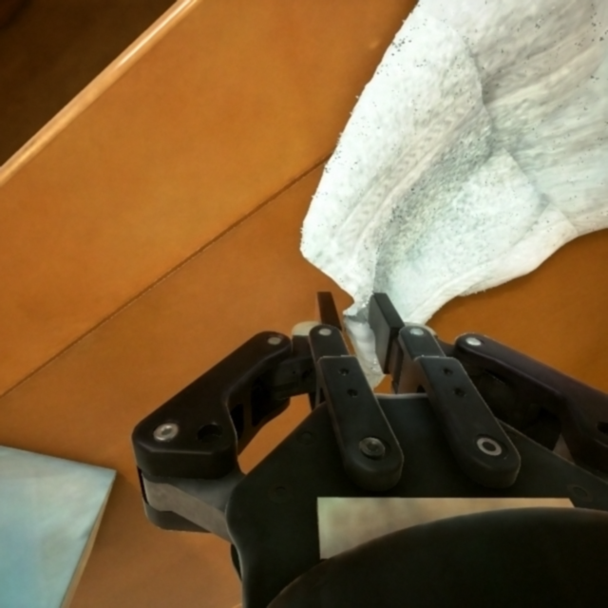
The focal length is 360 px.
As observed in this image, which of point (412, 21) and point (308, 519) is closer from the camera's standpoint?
point (308, 519)

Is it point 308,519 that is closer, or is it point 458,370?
point 308,519

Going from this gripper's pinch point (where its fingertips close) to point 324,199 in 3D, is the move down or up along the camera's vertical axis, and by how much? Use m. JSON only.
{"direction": "up", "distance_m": 0.041}

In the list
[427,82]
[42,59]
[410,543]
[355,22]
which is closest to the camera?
[410,543]

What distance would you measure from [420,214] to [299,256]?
6.7 cm

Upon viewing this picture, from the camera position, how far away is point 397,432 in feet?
0.286

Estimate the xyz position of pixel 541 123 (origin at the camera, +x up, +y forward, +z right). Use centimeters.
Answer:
(8.3, 16.6, 10.9)

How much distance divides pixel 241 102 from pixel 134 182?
2.57 inches

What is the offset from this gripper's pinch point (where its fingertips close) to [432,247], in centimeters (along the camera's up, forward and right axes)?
(3.4, 1.3, 4.5)

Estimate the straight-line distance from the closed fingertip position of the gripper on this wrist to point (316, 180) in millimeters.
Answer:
69

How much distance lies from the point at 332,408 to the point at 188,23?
0.541 feet

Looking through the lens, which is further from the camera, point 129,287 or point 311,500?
point 129,287

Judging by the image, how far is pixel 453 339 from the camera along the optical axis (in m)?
0.234

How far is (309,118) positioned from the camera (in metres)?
0.169

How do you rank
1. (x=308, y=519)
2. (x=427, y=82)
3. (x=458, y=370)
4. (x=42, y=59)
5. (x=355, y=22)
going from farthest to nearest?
(x=42, y=59), (x=355, y=22), (x=427, y=82), (x=458, y=370), (x=308, y=519)

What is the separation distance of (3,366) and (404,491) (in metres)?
0.252

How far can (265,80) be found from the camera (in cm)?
16.1

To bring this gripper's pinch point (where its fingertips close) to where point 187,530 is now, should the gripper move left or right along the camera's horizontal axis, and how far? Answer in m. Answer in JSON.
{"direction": "left", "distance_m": 0.050}

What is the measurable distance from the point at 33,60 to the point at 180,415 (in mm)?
440

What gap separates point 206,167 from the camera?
17.6 centimetres

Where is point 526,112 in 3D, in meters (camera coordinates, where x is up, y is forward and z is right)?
(0.086, 0.161, 0.100)

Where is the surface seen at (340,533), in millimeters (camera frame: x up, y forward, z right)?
(-40, 63, 6)

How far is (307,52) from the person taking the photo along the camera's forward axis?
15.7 centimetres

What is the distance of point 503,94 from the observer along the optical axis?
15.5cm

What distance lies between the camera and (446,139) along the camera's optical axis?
0.149 metres

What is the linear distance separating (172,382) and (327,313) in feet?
0.453

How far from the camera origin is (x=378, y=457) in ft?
0.233
